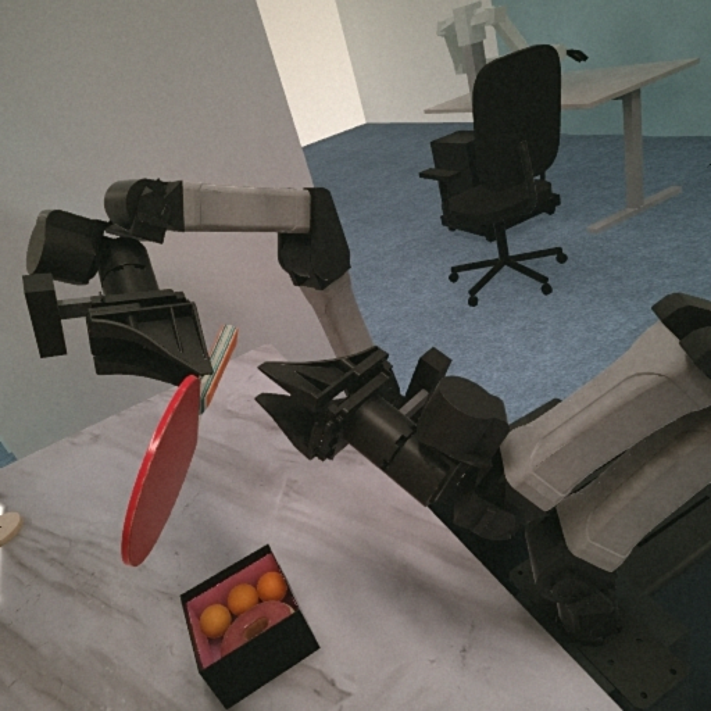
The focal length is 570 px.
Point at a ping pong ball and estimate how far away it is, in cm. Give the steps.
Position in the image: (240, 596)
Edge pixels: (229, 606), (255, 589)
Apparent size = sqrt((255 - 229)^2 + (606 - 589)^2) = 31 px
Actual size ≈ 3.8 cm
Distance from the camera = focal length * actual size / apparent size = 570 * 3.8 / 31 = 69.9 cm
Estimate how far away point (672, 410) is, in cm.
45.3
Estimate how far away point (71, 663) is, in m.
0.776
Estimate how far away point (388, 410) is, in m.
0.547
